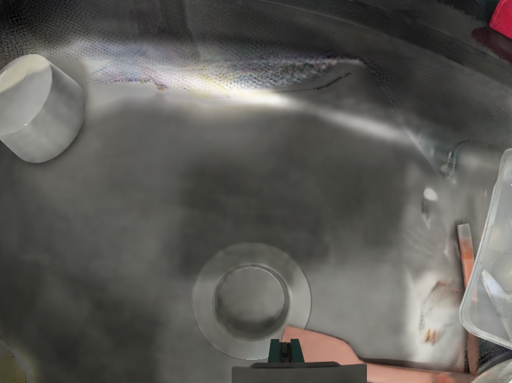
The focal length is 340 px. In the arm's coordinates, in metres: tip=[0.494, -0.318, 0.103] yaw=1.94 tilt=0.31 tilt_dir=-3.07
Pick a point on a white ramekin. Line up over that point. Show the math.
White ramekin: at (37, 118)
Where the gripper would land: (269, 327)
Error right in the picture ≈ -0.169 m
Error up in the picture ≈ 0.143 m
Picture right, in the arm's axes = (cos(yaw), sin(yaw)) = (cos(1.94), sin(1.94)) = (-0.361, 0.933)
Picture up, in the arm's axes = (-sin(yaw), cos(yaw)) = (-0.933, -0.361)
Move = error right × picture right + error up × picture up = -0.169 × (-0.361, 0.933) + 0.143 × (-0.933, -0.361) = (-0.072, -0.209) m
Target = tip + move = (0.494, -0.318) + (-0.072, -0.209) = (0.422, -0.527) m
Length of the move = √((-0.072)² + (-0.209)²) = 0.221 m
Lined up already (within 0.02 m)? 0.221 ≥ 0.02, so no
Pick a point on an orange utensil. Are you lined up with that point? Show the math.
Orange utensil: at (465, 246)
Where the gripper would land: (269, 327)
Error right in the picture ≈ 0.158 m
Error up in the picture ≈ 0.058 m
Picture right, in the arm's axes = (cos(yaw), sin(yaw)) = (cos(1.94), sin(1.94)) = (-0.361, 0.933)
Picture up, in the arm's axes = (-sin(yaw), cos(yaw)) = (-0.933, -0.361)
Move = error right × picture right + error up × picture up = 0.158 × (-0.361, 0.933) + 0.058 × (-0.933, -0.361) = (-0.111, 0.126) m
Target = tip + move = (0.494, -0.318) + (-0.111, 0.126) = (0.383, -0.192) m
Length of the move = √((-0.111)² + 0.126²) = 0.168 m
Lined up (within 0.02 m)? 0.168 ≥ 0.02, so no
